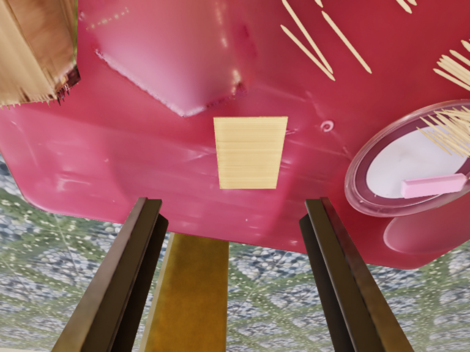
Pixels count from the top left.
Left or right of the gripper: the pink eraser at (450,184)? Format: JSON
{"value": "right"}
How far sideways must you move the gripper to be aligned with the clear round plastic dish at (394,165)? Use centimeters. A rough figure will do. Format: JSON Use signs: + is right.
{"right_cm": 17}
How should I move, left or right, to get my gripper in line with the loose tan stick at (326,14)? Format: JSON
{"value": "right"}
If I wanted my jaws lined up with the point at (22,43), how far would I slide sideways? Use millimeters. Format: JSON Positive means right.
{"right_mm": -117}
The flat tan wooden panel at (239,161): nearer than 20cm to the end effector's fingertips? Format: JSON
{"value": true}
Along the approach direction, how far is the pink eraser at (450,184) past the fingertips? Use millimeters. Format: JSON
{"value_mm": 79}
